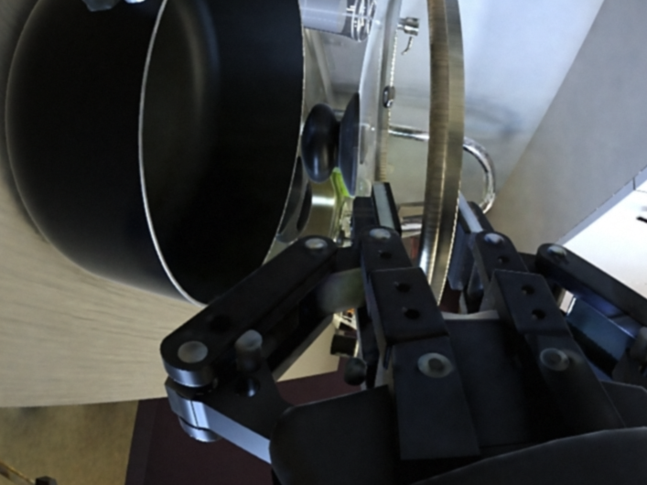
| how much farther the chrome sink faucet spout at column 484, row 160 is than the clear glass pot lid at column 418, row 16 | 725 mm |
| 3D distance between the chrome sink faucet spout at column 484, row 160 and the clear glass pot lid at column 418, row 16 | 785 mm |
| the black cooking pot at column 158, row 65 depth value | 329 mm |
